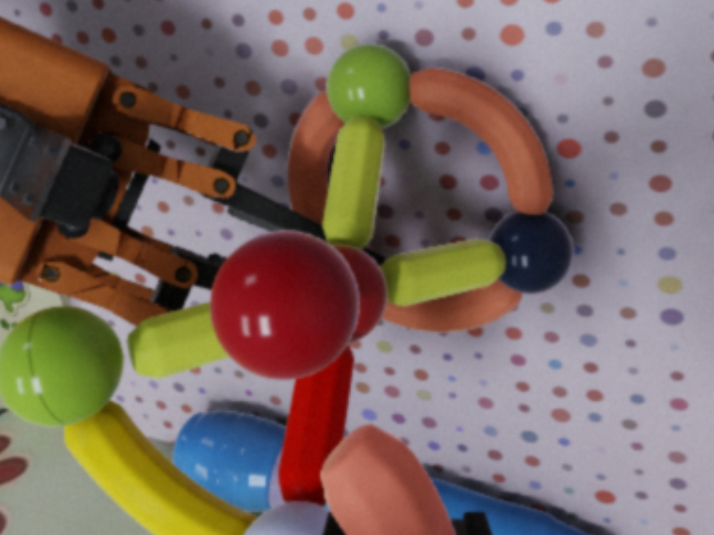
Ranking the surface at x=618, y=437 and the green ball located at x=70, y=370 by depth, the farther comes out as the surface at x=618, y=437.
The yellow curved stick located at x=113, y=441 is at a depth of 9.3 inches.
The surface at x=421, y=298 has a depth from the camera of 11.0 inches.
